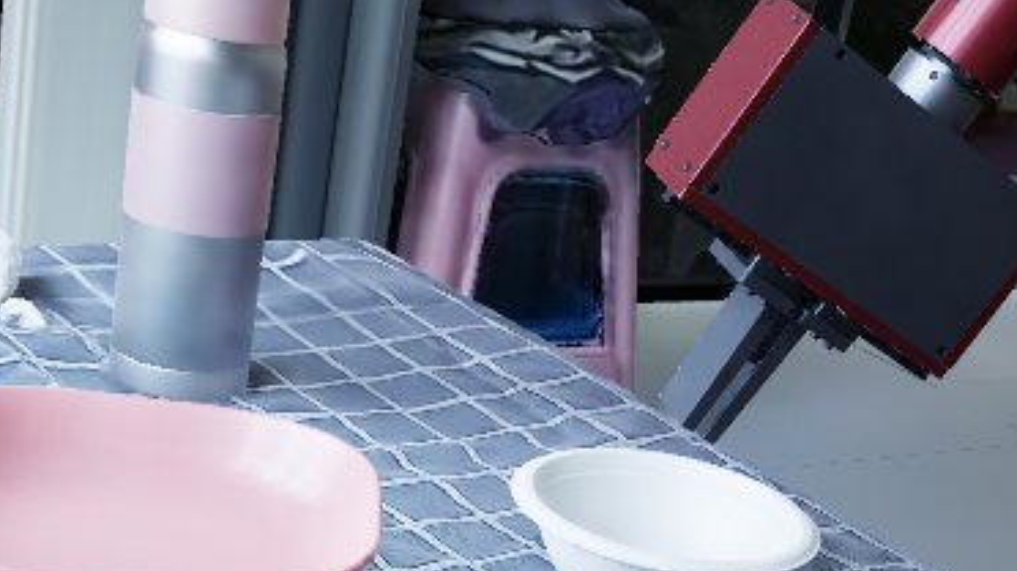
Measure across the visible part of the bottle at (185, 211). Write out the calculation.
Real size ≈ 6.8 cm
Edge pixels: (123, 205), (267, 221)
Size in pixels = √((267 - 123)² + (221 - 205)²) = 145 px
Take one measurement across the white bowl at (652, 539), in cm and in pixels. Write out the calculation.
Real size ≈ 11.6 cm
Edge pixels: (527, 514), (798, 568)
Size in pixels = √((798 - 527)² + (568 - 514)²) = 276 px
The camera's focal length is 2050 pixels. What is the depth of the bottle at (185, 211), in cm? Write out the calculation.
Depth = focal length · real size / size in pixels = 2050 · 6.8 / 145 = 96.1 cm
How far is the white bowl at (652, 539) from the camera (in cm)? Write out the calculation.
Depth = focal length · real size / size in pixels = 2050 · 11.6 / 276 = 86.2 cm
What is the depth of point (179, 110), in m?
0.964
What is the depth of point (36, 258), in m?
1.153
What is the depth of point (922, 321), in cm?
83.8
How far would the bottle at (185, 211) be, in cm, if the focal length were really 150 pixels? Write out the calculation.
Depth = focal length · real size / size in pixels = 150 · 6.8 / 145 = 7.0 cm
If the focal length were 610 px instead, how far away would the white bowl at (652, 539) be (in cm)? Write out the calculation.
Depth = focal length · real size / size in pixels = 610 · 11.6 / 276 = 25.6 cm
